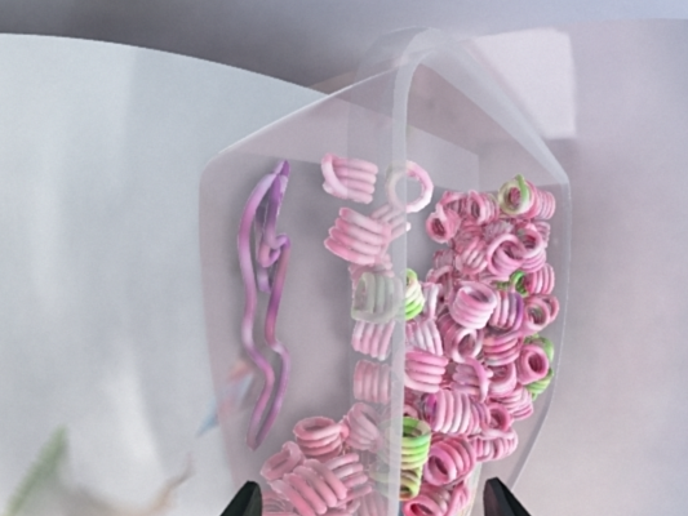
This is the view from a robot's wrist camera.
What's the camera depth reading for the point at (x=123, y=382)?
15.8 centimeters.
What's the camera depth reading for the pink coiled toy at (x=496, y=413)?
31.0 centimeters.
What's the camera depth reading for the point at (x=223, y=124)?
19.8 centimeters.
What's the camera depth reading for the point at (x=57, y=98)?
12.2 centimeters.
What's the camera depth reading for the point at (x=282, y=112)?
23.0 centimeters.
